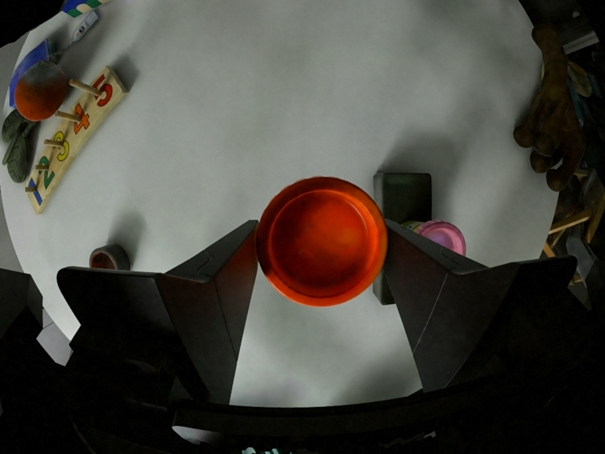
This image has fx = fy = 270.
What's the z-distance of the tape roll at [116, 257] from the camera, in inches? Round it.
The camera is 9 inches from the tape roll at [116, 257].
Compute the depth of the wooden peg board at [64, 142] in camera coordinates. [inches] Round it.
Its depth is about 9 inches.
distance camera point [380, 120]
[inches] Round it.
10 inches or so.
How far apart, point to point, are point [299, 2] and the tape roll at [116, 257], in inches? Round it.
It comes to 13 inches.
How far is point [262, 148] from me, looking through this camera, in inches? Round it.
About 10 inches.
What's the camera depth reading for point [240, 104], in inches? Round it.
Maybe 9 inches.
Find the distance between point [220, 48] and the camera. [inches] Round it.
9 inches or so.
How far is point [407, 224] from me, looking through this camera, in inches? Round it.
It's roughly 8 inches from the lens.
